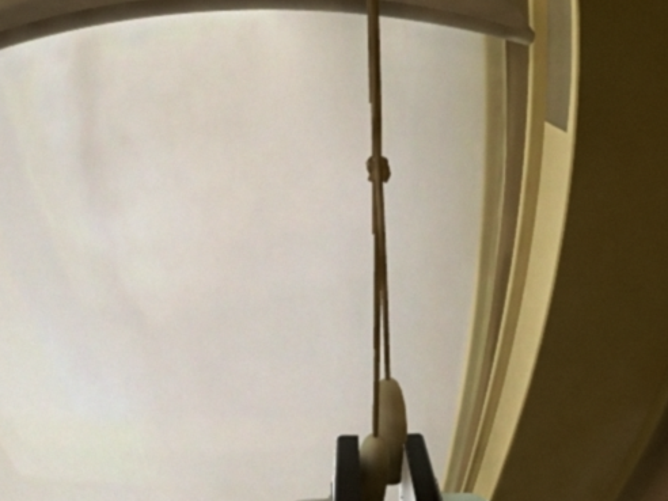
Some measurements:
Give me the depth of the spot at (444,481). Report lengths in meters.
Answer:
0.172 m
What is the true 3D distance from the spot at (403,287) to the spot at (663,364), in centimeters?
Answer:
20.6 cm
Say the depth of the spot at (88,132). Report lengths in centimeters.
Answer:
9.0 cm
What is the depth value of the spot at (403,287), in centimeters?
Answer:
13.3 cm
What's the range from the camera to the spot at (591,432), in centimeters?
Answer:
18.6 cm
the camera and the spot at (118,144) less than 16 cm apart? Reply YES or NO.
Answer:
YES
